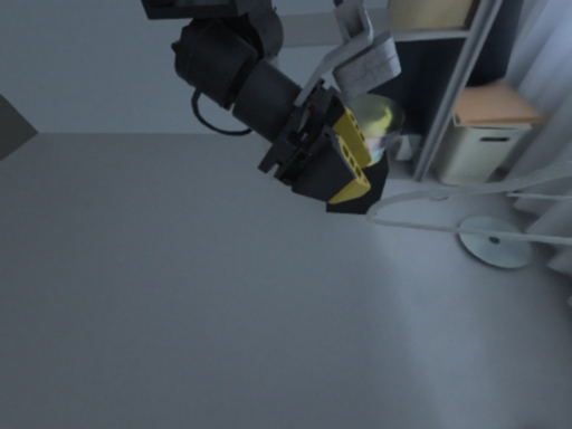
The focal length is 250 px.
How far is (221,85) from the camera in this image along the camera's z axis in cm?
20.4

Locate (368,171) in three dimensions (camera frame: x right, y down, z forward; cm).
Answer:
(36.0, -18.9, 108.5)

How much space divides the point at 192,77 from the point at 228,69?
0.111 feet

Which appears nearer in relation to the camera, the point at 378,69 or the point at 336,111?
the point at 378,69

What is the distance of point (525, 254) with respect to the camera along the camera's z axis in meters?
1.061

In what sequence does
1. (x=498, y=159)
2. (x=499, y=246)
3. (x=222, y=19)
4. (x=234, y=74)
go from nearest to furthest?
1. (x=234, y=74)
2. (x=222, y=19)
3. (x=499, y=246)
4. (x=498, y=159)

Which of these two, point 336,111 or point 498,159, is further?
point 498,159

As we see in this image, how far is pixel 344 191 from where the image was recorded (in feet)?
0.706

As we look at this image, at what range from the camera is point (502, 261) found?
1.050m

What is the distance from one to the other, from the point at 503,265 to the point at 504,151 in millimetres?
587

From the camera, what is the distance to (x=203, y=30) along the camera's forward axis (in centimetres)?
19.0

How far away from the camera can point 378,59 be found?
0.162 m

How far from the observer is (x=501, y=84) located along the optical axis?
4.304ft

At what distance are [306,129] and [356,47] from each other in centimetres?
6.9

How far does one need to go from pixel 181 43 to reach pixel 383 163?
3.404 feet

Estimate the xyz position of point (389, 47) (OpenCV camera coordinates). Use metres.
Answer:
(0.066, -0.106, 0.157)

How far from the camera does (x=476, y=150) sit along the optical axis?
126.4 cm
